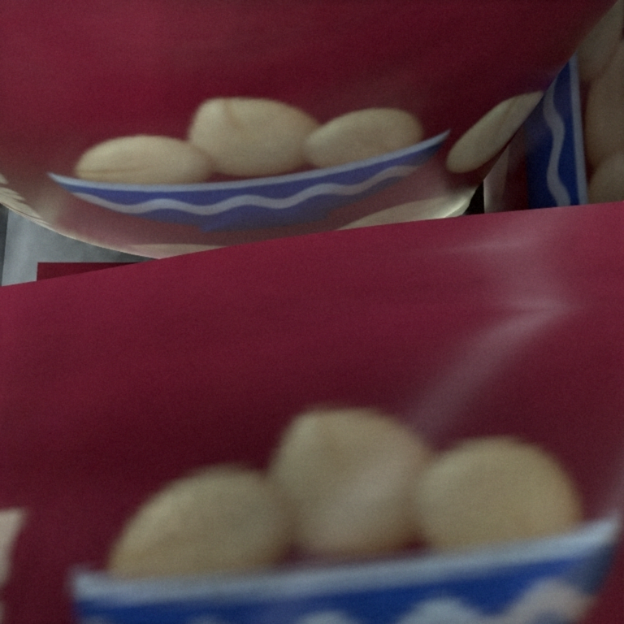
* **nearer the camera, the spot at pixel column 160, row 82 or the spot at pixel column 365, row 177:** the spot at pixel column 160, row 82
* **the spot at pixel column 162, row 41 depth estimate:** 0.077m
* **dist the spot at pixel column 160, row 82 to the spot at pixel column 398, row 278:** 0.037m
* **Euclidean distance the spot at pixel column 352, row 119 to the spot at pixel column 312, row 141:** 0.006m
